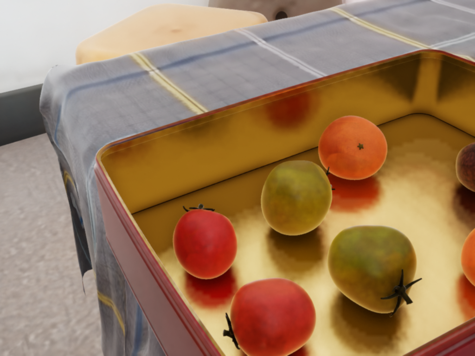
[request] How much jaw opening does the green tomato at (291, 182) require, in mm?
[reply] Around 35 millimetres
[request] In the real world, how wide is the red tomato at (199, 227), in mm?
[reply] Around 31 millimetres
[request] Quick check: width of the orange mandarin at (357, 158), in mm?
[reply] Around 39 millimetres
[request] i need the depth for the green tomato at (291, 182)
I need it in mm.
[reply] Around 262 millimetres
[request] What's the depth to the red tomato at (199, 227), in mm?
[reply] Around 248 millimetres
